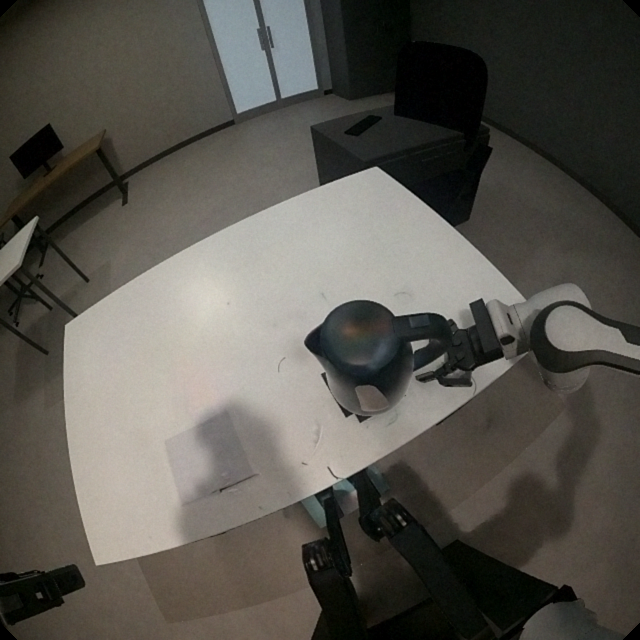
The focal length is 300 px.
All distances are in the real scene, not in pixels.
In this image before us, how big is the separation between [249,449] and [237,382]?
0.480 feet

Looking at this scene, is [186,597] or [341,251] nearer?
[341,251]

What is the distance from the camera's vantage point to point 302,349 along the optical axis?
2.101ft

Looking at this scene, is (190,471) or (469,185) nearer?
(190,471)

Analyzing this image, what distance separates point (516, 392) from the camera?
3.975 feet

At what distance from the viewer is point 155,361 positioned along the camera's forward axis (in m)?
0.672

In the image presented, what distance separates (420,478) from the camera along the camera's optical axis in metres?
1.102

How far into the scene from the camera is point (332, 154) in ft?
4.274

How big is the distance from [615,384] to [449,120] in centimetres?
168.5

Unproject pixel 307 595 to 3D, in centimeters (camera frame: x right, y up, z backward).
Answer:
(-5.2, -114.1, -89.1)

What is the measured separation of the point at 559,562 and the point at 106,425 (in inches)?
72.09

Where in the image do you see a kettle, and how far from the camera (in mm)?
(380,361), 391 mm

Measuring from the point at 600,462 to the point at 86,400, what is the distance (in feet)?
6.936

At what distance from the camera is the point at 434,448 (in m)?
1.158

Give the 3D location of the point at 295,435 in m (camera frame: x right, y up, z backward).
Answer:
(-0.047, -0.220, -0.549)

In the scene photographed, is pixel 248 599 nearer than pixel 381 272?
No

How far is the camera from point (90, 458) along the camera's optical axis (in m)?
0.553

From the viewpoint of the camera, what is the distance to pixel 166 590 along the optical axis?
90.3cm
